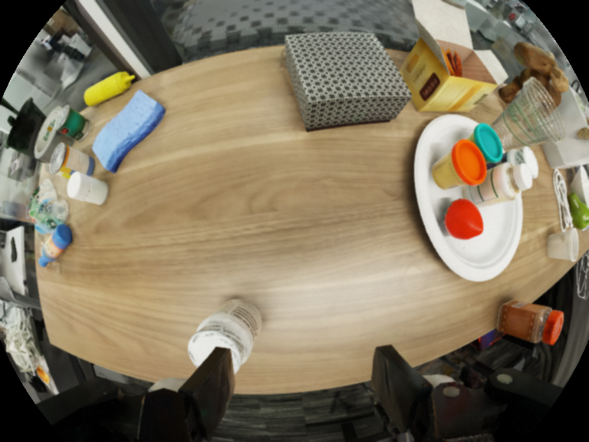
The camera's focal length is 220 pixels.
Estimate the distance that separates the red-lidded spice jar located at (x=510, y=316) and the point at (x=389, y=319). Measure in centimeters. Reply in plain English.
Straight-line distance, the red-lidded spice jar located at (x=510, y=316) to the point at (x=389, y=319): 20.4 cm.
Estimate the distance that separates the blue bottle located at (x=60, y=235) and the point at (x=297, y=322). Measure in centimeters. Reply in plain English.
Straight-line distance, the blue bottle located at (x=60, y=235) to the point at (x=297, y=322): 35.4 cm.
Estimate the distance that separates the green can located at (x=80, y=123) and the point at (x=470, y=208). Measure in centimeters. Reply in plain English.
Straight-line distance, the green can located at (x=80, y=123) to the point at (x=470, y=208): 55.3 cm.
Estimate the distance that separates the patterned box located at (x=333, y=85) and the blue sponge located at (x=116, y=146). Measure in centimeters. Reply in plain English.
Straight-line distance, the patterned box located at (x=333, y=85) to the blue sponge located at (x=116, y=146): 26.8 cm.
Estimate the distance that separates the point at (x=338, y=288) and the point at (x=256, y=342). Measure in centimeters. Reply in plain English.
Straight-line distance, the point at (x=338, y=288) to the point at (x=256, y=342): 10.4 cm.
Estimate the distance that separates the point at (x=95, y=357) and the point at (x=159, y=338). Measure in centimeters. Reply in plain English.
Straight-line distance, the point at (x=95, y=357) to the point at (x=159, y=338): 16.7 cm.
